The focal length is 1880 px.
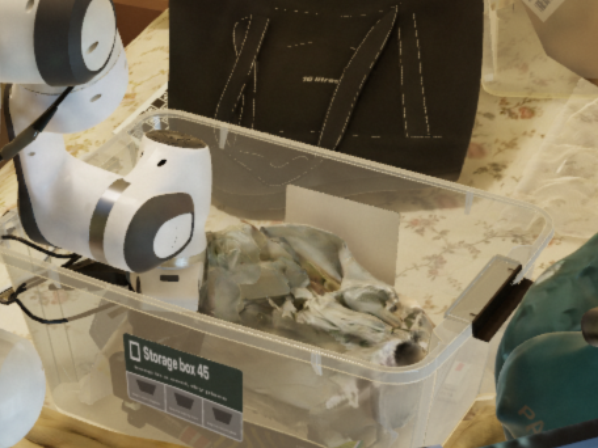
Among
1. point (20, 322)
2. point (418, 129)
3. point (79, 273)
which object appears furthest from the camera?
point (418, 129)

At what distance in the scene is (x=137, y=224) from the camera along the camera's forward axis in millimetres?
1962

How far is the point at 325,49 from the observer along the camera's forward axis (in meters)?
2.671

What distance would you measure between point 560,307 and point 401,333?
0.290 m

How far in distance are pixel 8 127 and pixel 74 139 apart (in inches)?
33.21

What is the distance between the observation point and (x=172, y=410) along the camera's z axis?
6.711 feet

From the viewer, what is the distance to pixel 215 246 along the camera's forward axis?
2.112 m

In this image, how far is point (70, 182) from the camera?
2002 mm

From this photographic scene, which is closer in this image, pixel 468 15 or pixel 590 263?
pixel 590 263

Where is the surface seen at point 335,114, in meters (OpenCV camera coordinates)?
(0.049, -0.150, 2.575)

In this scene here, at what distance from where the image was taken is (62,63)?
1.619 m

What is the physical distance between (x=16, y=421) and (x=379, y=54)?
123.5cm

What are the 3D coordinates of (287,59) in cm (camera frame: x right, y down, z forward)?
(-1.6, -23.4, 266.2)

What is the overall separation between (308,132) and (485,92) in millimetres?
412

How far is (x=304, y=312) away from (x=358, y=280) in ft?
0.301

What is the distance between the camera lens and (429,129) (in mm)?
2589

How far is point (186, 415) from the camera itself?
2037 millimetres

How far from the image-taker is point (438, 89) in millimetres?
2630

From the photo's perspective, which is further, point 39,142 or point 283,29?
point 283,29

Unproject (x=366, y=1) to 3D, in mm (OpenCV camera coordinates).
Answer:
(98, -324, 2738)

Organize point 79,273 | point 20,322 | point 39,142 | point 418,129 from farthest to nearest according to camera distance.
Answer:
point 418,129 > point 20,322 > point 79,273 > point 39,142

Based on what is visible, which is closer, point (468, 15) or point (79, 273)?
point (79, 273)

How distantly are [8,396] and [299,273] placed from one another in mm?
716
